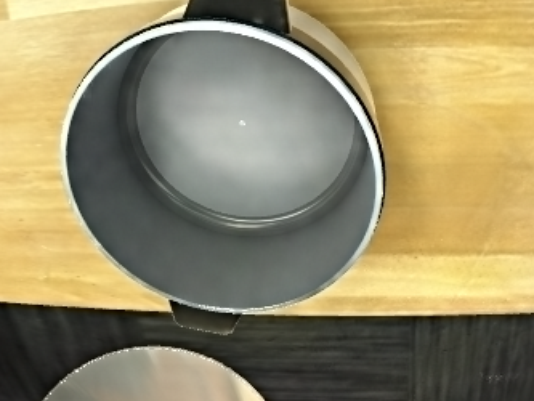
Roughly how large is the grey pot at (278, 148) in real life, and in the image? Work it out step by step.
Real size ≈ 13.1 cm
Edges: (110, 262), (350, 53)
Size in pixels = sqrt((350 - 110)^2 + (262 - 53)^2) = 318 px
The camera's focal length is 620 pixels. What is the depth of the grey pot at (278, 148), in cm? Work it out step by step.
Depth = focal length * real size / size in pixels = 620 * 13.1 / 318 = 25.5 cm
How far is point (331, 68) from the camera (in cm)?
20.5
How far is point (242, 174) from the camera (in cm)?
29.1
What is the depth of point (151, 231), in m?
0.280
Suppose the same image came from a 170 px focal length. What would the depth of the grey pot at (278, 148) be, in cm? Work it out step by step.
Depth = focal length * real size / size in pixels = 170 * 13.1 / 318 = 7.0 cm
